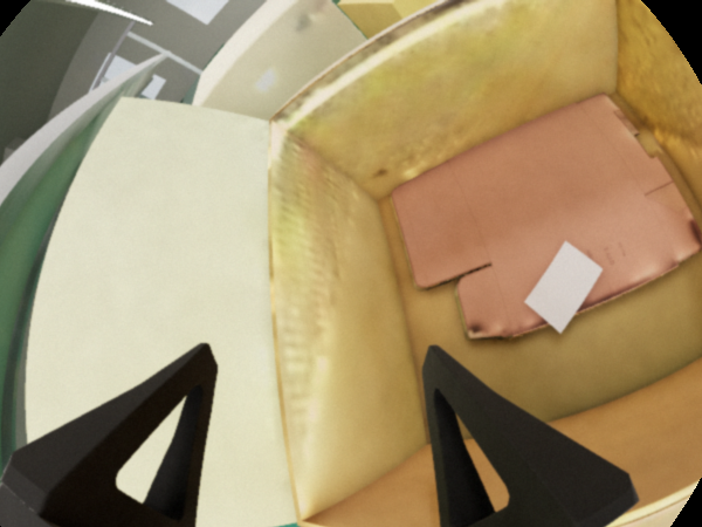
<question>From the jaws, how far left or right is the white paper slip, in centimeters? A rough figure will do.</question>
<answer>right by 23 cm</answer>
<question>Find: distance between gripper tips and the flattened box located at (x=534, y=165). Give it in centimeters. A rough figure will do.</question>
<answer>35 cm</answer>
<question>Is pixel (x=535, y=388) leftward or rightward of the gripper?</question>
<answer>right</answer>
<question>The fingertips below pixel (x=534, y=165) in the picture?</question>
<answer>yes</answer>
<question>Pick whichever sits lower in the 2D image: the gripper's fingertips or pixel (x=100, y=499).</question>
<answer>pixel (x=100, y=499)</answer>
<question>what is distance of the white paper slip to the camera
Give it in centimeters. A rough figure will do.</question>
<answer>24 cm</answer>
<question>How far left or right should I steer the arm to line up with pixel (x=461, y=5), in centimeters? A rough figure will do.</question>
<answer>right by 12 cm</answer>
